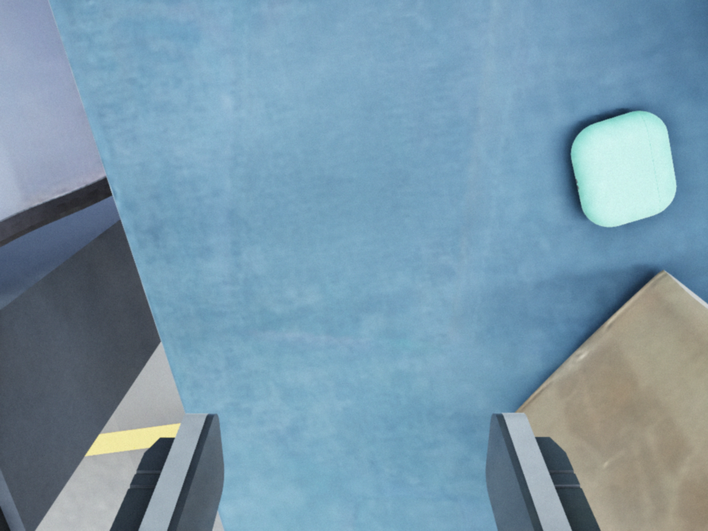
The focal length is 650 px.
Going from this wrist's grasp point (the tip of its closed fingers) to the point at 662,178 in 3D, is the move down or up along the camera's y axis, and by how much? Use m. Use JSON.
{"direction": "up", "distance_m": 0.084}

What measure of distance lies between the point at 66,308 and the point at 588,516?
47.2 cm

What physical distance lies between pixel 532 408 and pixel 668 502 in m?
0.12

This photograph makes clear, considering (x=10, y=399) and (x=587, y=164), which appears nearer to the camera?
(x=587, y=164)

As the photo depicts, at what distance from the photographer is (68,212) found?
0.45 m

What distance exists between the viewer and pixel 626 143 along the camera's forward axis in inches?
12.07

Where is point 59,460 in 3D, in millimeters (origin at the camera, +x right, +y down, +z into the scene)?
(-213, 140, 468)

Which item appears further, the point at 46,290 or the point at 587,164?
the point at 46,290

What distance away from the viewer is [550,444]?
14.0cm

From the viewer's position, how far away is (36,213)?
0.43 meters

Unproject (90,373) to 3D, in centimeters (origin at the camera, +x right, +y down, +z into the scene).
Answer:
(-21.6, 8.8, 53.3)

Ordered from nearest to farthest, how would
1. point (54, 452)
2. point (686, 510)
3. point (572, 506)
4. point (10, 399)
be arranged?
1. point (572, 506)
2. point (686, 510)
3. point (10, 399)
4. point (54, 452)

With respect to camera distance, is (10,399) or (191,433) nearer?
(191,433)

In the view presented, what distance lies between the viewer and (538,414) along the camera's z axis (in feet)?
1.17

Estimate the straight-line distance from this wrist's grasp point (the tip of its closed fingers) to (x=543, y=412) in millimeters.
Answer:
232

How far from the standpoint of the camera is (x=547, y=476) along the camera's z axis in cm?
12.6

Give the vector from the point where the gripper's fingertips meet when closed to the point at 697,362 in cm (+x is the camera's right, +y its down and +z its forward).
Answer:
(14.5, -0.1, 12.6)

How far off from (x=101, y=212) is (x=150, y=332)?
0.14 meters

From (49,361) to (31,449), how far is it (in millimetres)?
65

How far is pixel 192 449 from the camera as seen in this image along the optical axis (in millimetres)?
133

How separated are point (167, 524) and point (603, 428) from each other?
24.2cm

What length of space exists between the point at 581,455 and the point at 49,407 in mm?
363

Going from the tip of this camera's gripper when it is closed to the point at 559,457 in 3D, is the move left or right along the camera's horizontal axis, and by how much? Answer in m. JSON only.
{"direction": "right", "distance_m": 0.043}

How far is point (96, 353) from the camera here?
1.793 ft

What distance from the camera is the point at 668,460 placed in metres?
0.26

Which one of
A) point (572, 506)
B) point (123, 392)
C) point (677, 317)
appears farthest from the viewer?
point (123, 392)

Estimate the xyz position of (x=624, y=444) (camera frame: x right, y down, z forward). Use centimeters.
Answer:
(11.8, 7.8, 28.4)
